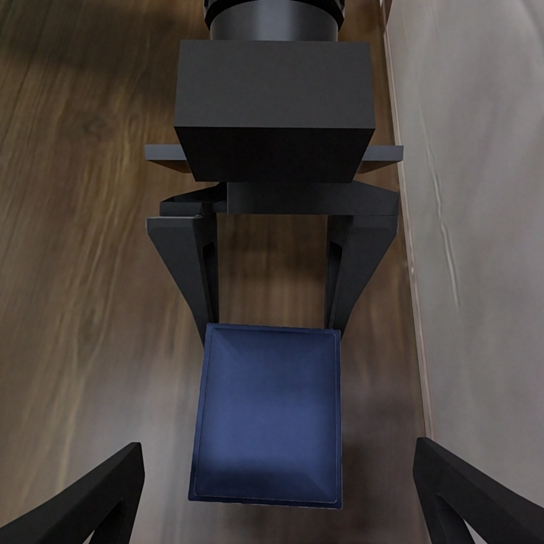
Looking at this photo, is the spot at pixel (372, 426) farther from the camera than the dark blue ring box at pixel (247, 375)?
yes
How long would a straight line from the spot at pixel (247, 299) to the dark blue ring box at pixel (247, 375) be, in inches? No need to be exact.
about 5 in
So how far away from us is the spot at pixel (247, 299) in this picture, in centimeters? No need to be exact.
about 27 cm
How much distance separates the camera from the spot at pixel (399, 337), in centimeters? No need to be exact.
about 26 cm
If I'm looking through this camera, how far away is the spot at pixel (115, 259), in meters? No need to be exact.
about 0.28 m
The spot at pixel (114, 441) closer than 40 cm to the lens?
yes
